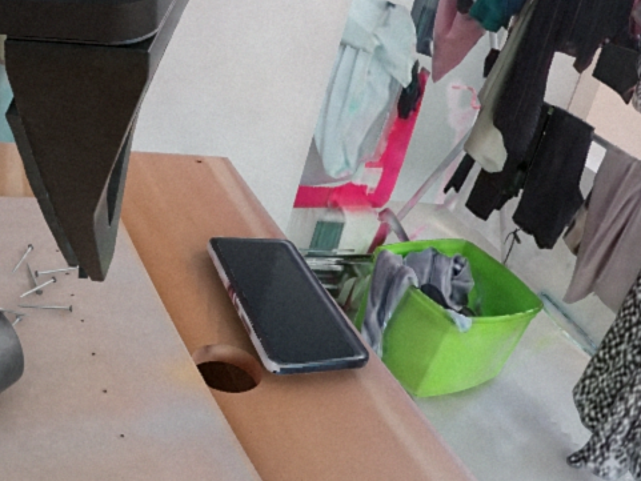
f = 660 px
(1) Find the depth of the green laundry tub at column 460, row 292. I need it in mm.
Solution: approximately 1674 millimetres
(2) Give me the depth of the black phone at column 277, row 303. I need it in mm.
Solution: approximately 501 millimetres
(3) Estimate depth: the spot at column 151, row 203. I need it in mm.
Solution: approximately 613 millimetres
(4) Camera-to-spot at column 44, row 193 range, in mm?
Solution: approximately 109 millimetres
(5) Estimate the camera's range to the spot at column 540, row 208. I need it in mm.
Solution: approximately 1839 millimetres
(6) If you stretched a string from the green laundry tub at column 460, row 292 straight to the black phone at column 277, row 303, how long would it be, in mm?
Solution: approximately 1239 millimetres
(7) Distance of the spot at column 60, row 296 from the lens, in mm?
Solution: approximately 434 millimetres
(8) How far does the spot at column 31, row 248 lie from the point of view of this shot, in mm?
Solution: approximately 466 millimetres
